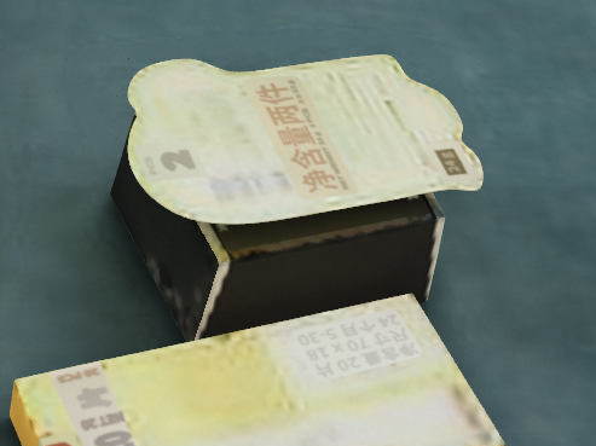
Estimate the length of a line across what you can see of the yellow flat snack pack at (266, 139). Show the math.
True size ≈ 12.3 cm
Edge pixels: (128, 143), (461, 135)
Size in the image = √((461 − 128)² + (143 − 135)²) = 333 px
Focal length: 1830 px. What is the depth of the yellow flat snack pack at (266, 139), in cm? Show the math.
Depth = focal length × true size ÷ size in the image = 1830 × 12.3 ÷ 333 = 67.6 cm
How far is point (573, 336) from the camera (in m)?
0.703
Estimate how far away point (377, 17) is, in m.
0.816
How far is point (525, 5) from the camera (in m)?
0.849
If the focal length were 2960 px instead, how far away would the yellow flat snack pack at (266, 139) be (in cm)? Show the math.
Depth = focal length × true size ÷ size in the image = 2960 × 12.3 ÷ 333 = 109.3 cm
